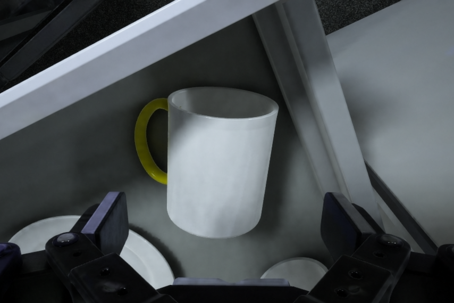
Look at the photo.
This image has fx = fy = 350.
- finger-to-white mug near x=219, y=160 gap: 8 centimeters
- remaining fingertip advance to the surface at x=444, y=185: 10 centimeters
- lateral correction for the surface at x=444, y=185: Right
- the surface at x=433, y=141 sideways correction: Right: 19 centimeters
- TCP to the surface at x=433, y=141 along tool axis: 16 centimeters
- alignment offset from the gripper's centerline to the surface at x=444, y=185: Right: 17 centimeters; down: 3 centimeters
